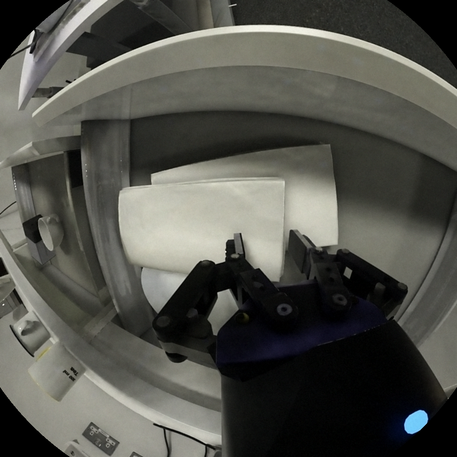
Figure out the distance from the fingertips to the spot at pixel column 112, row 243.
1: 23.5 cm
2: 96.5 cm
3: 47.6 cm
-> 1
Shift needed to aim at the spot at pixel column 115, row 260, excluding any forward motion?
1: 21.6 cm to the right, then 7.9 cm down
2: 21.6 cm to the right, then 7.9 cm up
3: 21.6 cm to the left, then 7.9 cm down
4: 21.6 cm to the left, then 7.9 cm up
-> 3
From the tips of the fingers, how far is it to the spot at pixel column 99, row 218?
1: 10.7 cm
2: 22.7 cm
3: 5.0 cm
4: 48.5 cm
-> 2
Teleop check — nudging the hand 3.8 cm forward, would it still be short of the spot at pixel column 115, row 260?
1: No
2: Yes
-> 2
